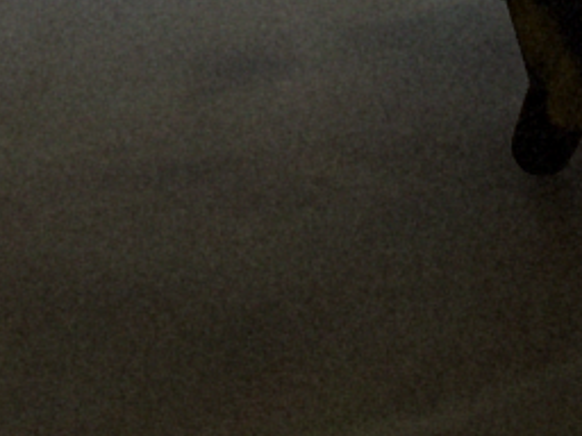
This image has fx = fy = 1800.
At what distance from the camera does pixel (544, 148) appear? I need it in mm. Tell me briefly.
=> Relative to the camera, pixel (544, 148) sits at a depth of 231 mm.
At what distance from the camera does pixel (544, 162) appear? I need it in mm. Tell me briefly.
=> Relative to the camera, pixel (544, 162) sits at a depth of 232 mm.
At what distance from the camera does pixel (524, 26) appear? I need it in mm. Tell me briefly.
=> Relative to the camera, pixel (524, 26) sits at a depth of 226 mm.
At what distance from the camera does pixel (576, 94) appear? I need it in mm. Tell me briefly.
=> Relative to the camera, pixel (576, 94) sits at a depth of 224 mm.
